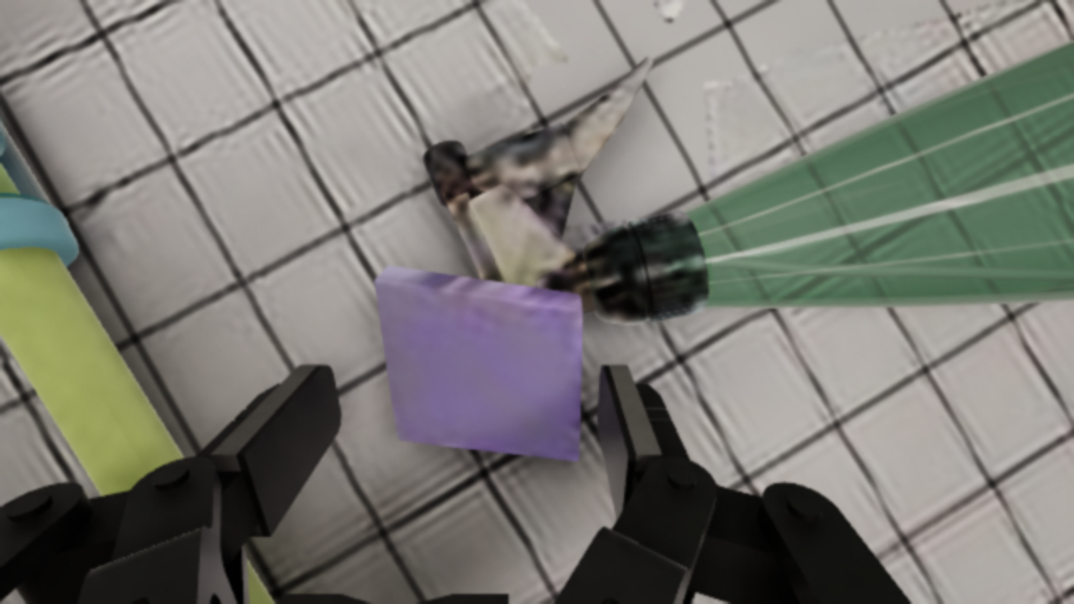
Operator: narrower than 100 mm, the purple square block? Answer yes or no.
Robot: yes
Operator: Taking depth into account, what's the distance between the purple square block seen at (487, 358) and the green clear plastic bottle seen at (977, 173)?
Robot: About 127 mm, straight-line.
